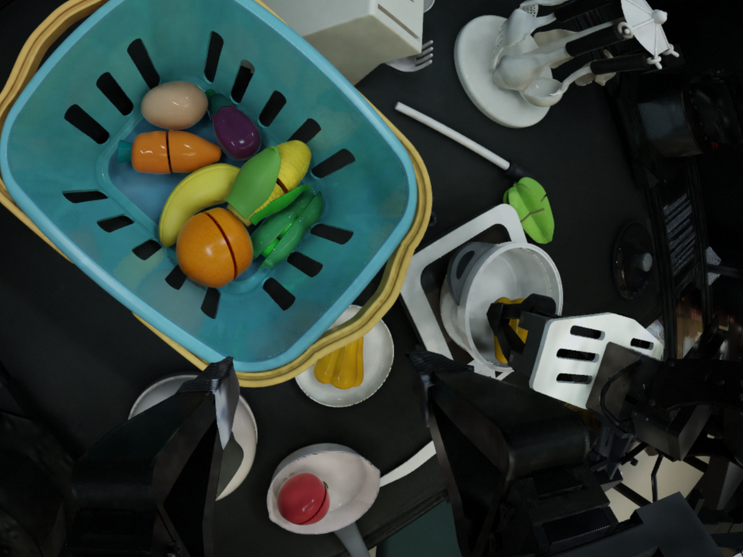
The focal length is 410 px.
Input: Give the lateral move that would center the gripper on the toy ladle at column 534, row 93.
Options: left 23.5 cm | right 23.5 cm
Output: right 23.5 cm
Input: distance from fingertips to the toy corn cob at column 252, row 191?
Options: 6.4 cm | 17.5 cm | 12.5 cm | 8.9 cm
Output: 17.5 cm
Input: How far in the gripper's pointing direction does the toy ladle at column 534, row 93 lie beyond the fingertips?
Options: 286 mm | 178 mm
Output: 286 mm
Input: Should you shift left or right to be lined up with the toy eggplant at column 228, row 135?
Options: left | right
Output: left
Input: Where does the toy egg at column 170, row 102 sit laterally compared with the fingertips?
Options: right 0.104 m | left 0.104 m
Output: left 0.104 m
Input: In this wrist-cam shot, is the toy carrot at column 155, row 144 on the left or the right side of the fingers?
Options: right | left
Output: left
